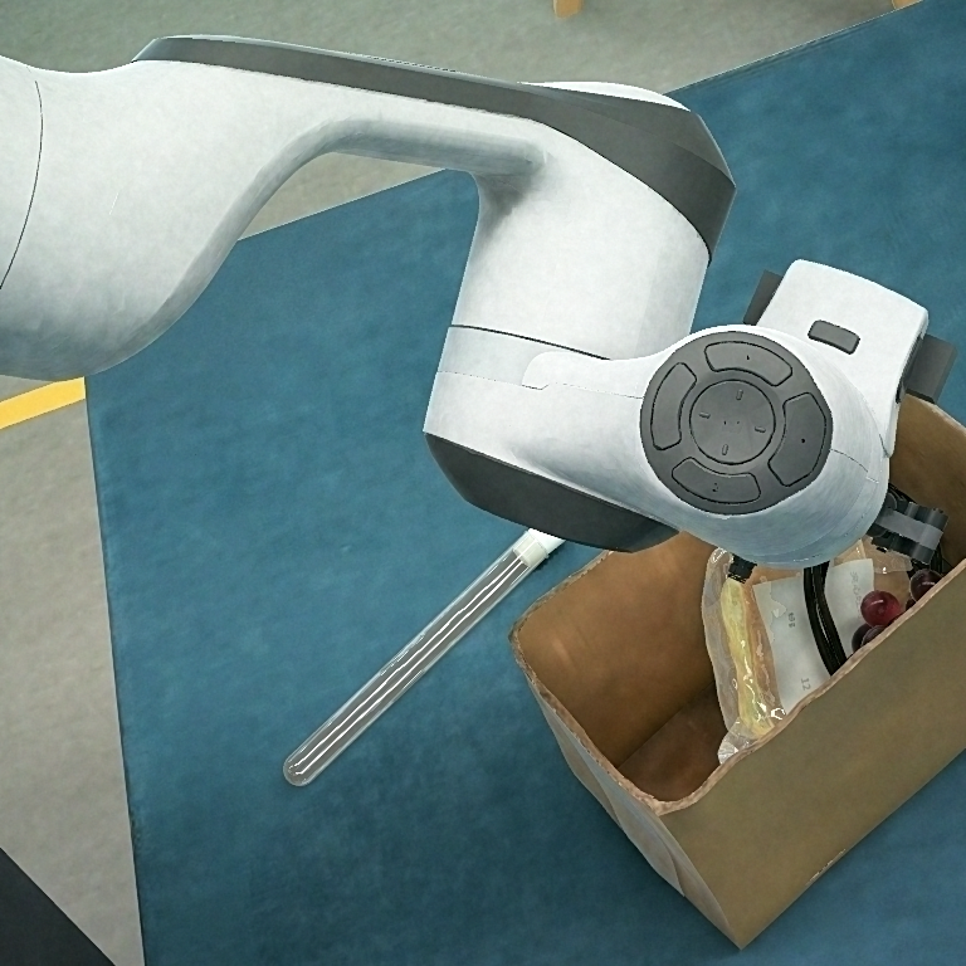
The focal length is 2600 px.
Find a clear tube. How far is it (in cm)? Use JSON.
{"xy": [404, 664], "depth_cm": 143.1}
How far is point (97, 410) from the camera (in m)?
1.634
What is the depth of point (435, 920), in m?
1.357
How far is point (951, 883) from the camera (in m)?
1.283
